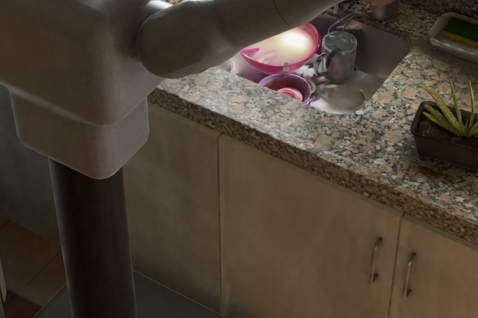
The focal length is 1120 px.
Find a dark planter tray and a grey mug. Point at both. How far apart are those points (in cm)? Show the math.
Dark planter tray: pixel (451, 126), depth ≈ 212.5 cm
Grey mug: pixel (344, 57), depth ≈ 246.7 cm
Gap in the image plane ≈ 21.8 cm
Depth gap = 246.7 - 212.5 = 34.2 cm
Total distance = √(gap in the image plane² + depth gap²) = √(21.8² + 34.2²) = 40.6 cm
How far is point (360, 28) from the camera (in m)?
2.519
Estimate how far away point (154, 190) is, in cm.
257.1
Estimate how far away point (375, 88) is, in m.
2.501
